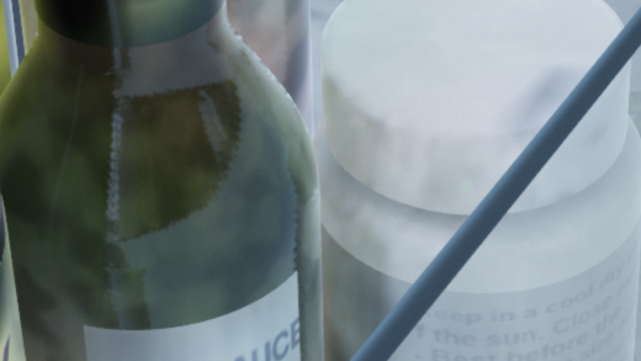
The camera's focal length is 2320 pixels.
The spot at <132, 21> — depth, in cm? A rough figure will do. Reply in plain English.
The spot at <132, 21> sits about 30 cm away.
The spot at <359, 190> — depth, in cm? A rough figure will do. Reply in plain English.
The spot at <359, 190> sits about 35 cm away.
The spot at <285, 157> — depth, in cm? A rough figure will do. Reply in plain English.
The spot at <285, 157> sits about 32 cm away.
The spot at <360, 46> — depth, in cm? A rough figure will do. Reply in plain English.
The spot at <360, 46> sits about 35 cm away.
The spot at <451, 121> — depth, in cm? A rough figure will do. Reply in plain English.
The spot at <451, 121> sits about 33 cm away.
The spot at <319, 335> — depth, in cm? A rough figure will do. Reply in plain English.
The spot at <319, 335> sits about 34 cm away.
